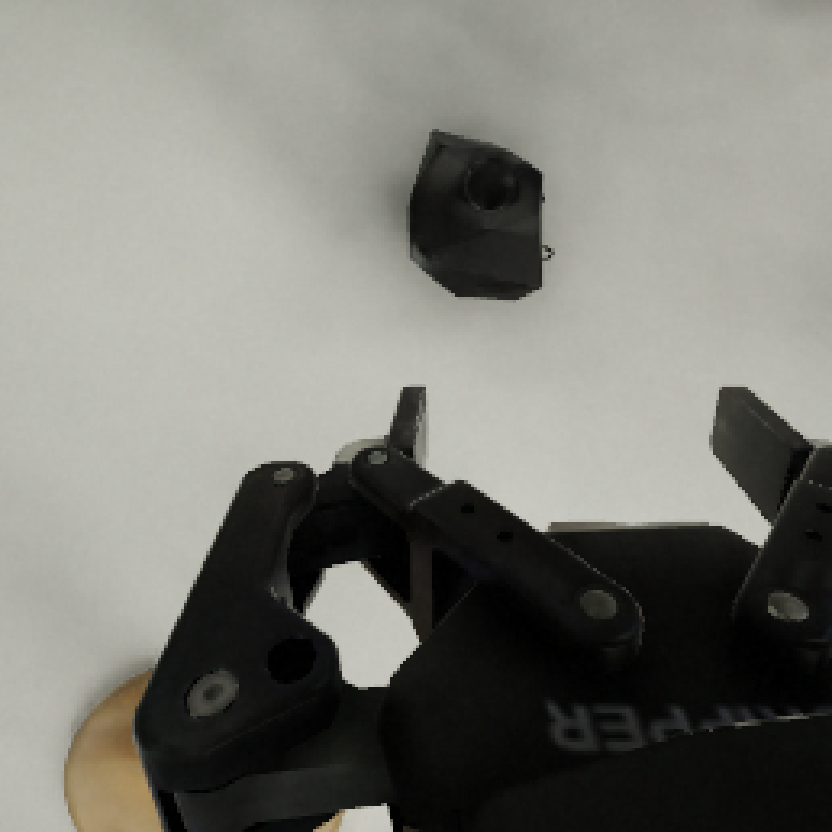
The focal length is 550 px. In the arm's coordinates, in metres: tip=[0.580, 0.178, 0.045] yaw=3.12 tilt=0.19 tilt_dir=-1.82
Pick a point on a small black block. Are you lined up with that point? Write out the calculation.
Small black block: pixel (485, 237)
Going straight down, the gripper lands at: (514, 336)
Error right in the image ≈ -0.020 m
Error up in the image ≈ 0.050 m
Image right, in the arm's axes = (cos(yaw), sin(yaw)) = (cos(3.12), sin(3.12)) = (-1.000, 0.022)
Image up, in the arm's axes = (-sin(yaw), cos(yaw)) = (-0.022, -1.000)
Move = error right × image right + error up × image up = -0.020 × (-1.000, 0.022) + 0.050 × (-0.022, -1.000) = (0.019, -0.050) m
New position = tip + move = (0.580, 0.178) + (0.019, -0.050) = (0.599, 0.128) m
Length of the move = √(0.019² + (-0.050)²) = 0.053 m
Lined up (within 0.02 m)? 0.053 ≥ 0.02, so no
